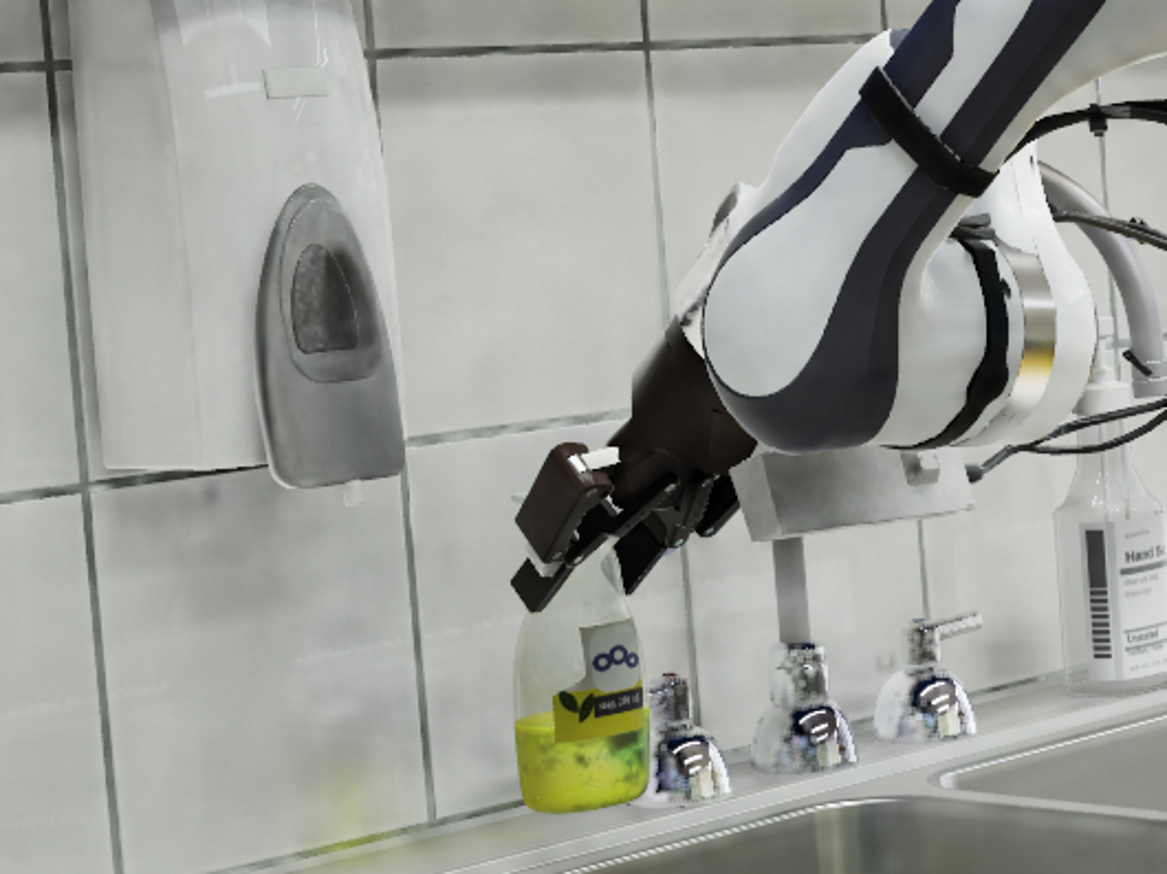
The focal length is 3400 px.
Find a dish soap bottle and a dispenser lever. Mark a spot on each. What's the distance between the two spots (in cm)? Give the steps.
Dish soap bottle: pixel (562, 773), depth: about 163.4 cm
Dispenser lever: pixel (302, 346), depth: about 158.0 cm
Difference in the image plane: about 23.8 cm
Depth difference = 163.4 - 158.0 = 5.4 cm
Straight-line distance = sqrt(difference in the image plane^2 + depth difference^2) = sqrt(23.8^2 + 5.4^2) = 24.4 cm
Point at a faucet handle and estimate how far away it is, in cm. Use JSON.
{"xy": [928, 639], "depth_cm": 191.2}
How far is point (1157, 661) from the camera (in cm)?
202.0
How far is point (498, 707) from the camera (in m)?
1.812
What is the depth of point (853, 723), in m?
2.003
